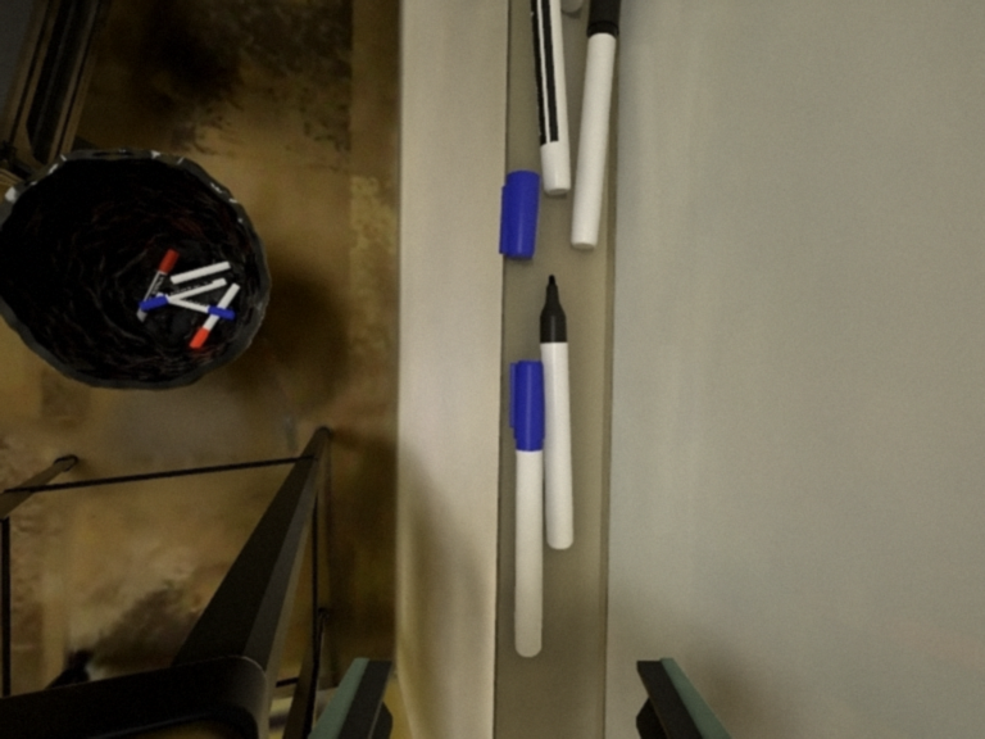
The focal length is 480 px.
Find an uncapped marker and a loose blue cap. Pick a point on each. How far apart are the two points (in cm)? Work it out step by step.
Uncapped marker: pixel (561, 426), depth: about 21.8 cm
Loose blue cap: pixel (522, 205), depth: about 20.5 cm
Gap in the image plane: about 9.9 cm
Depth gap = 21.8 - 20.5 = 1.3 cm
Straight-line distance = sqrt(gap in the image plane^2 + depth gap^2) = sqrt(9.9^2 + 1.3^2) = 10.0 cm
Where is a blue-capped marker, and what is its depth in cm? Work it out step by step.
Location: (531, 418)
Opposite edges: (527, 360), (527, 656)
Size in pixels = 656 - 360 = 296 px
Physical size: about 13.6 cm
Distance from the camera = focal length * physical size / size in pixels = 480 * 13.6 / 296 = 22.1 cm
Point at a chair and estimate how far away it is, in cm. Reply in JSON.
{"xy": [257, 586], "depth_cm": 40.0}
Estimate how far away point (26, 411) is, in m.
0.80
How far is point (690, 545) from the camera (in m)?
0.18
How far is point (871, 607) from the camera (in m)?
0.12
